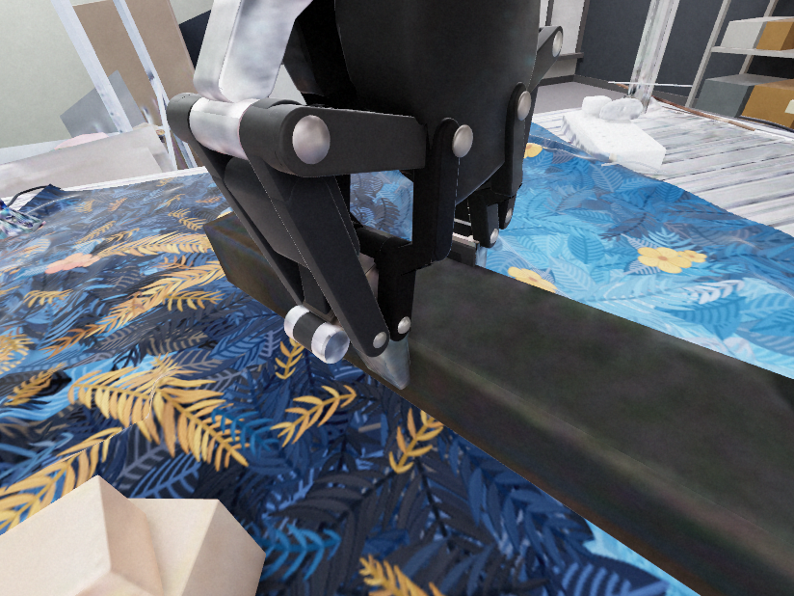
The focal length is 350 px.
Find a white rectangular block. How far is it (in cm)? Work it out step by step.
Location: (602, 121)
Opposite edges: (561, 122), (647, 134)
Size in pixels = √((647 − 561)² + (134 − 122)²) = 87 px
Real size ≈ 13.7 cm
Depth = focal length × real size / size in pixels = 350 × 13.7 / 87 = 55.1 cm
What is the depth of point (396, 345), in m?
0.118
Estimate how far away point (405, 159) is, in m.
0.073
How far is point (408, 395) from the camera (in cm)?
14.4
